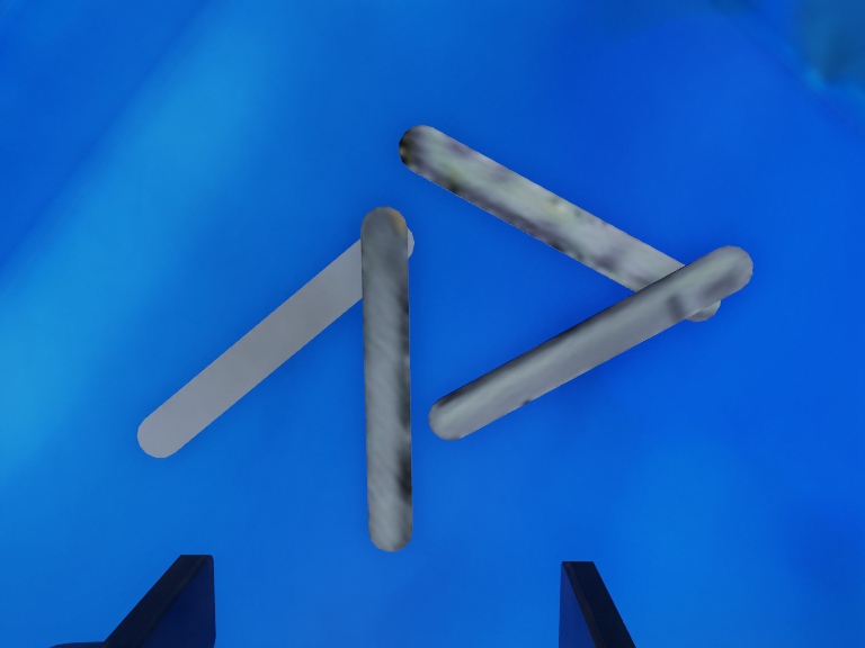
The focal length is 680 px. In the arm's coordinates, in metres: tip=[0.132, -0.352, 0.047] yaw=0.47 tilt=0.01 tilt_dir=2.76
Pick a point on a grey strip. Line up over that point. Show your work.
Grey strip: pixel (395, 437)
Where the gripper would land: (403, 508)
Offset right in the picture ≈ -0.003 m
Offset up in the picture ≈ 0.021 m
Picture right, in the arm's axes = (cos(yaw), sin(yaw)) = (cos(0.47), sin(0.47)) = (0.892, 0.453)
Picture up, in the arm's axes = (-sin(yaw), cos(yaw)) = (-0.453, 0.892)
Move = offset right * picture right + offset up * picture up = -0.003 * (0.892, 0.453) + 0.021 * (-0.453, 0.892) = (-0.012, 0.017) m
New position = tip + move = (0.132, -0.352) + (-0.012, 0.017) = (0.120, -0.335) m
Distance to move = sqrt((-0.012)^2 + 0.017^2) = 0.021 m
Lined up before the move (within 0.02 m)? 0.021 >= 0.02, so no
